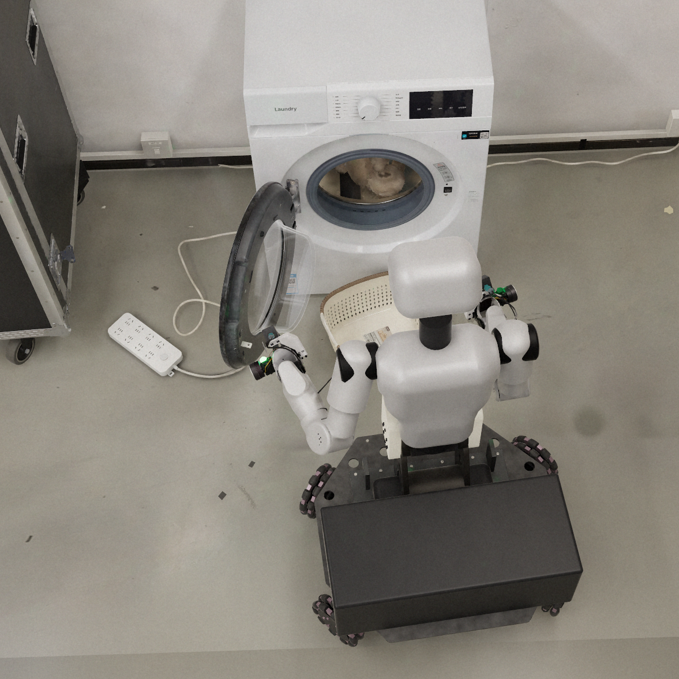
What distance is the washer drawer near column 299, row 107 from the camera at (feet)? Format: JSON

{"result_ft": 9.3}

Is the white power cable near column 188, row 273 farther from the camera than point column 3, row 94, or is it the other way around? Format: JSON

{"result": "white power cable near column 188, row 273"}

Please tell me whether the open washing machine door near column 256, row 280 or the white power strip near column 157, row 361 is farther from the camera. Format: JSON

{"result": "white power strip"}

what depth is point column 250, row 561 at
(in feet) Format: JSON

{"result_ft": 10.1}

What is the depth value of point column 627, row 48 (feet)? Format: JSON

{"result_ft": 11.2}

Not the pixel distance, the real one: how far is the washer drawer near column 299, row 107 from point column 250, row 561 (feet)? Format: JSON

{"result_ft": 3.9}

How far away from the viewer does point column 1, row 178 sit (feet)? Format: JSON

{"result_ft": 9.0}

Where along the depth axis is point column 612, row 444, counting from the camera (feet)? Format: JSON

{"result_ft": 10.6}

